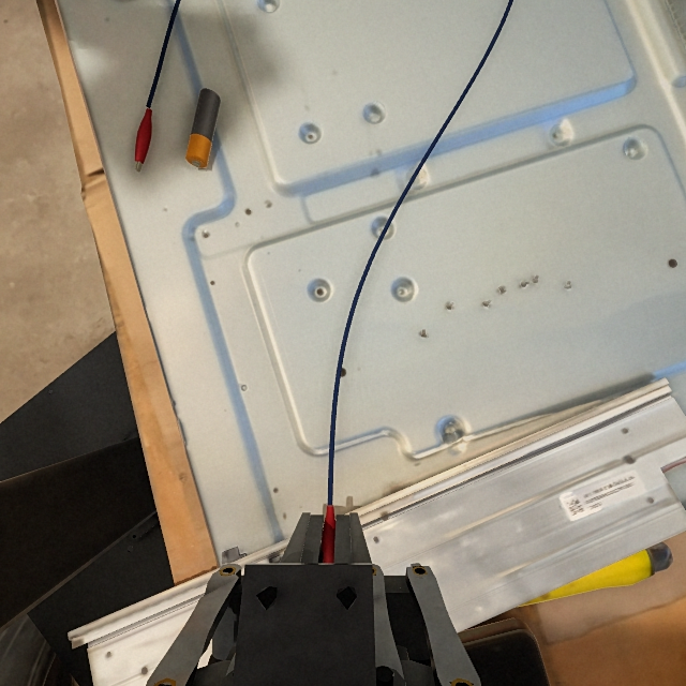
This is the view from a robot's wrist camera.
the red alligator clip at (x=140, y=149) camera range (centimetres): 24.0
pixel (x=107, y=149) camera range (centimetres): 24.5
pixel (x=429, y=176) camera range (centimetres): 24.9
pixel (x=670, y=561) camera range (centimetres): 24.4
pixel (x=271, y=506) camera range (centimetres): 22.9
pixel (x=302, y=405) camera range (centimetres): 23.3
